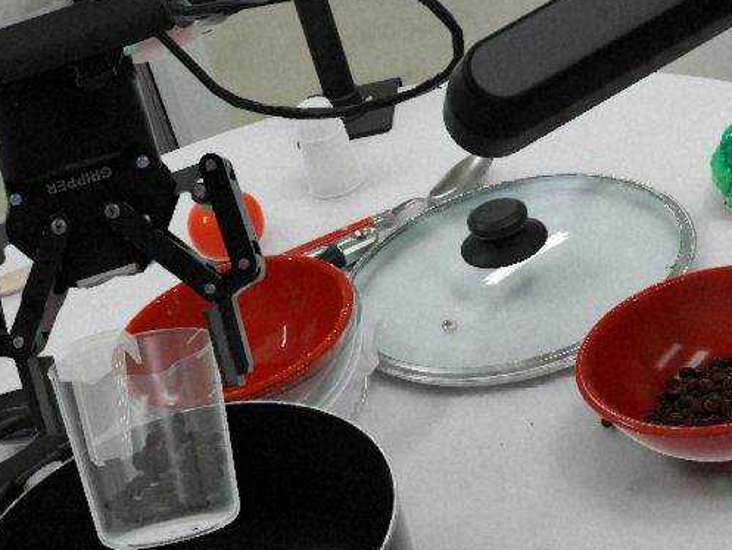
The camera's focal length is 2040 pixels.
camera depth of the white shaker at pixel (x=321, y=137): 1539 mm.
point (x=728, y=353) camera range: 1233 mm.
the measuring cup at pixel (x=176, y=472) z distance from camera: 907 mm.
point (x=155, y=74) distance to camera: 1971 mm.
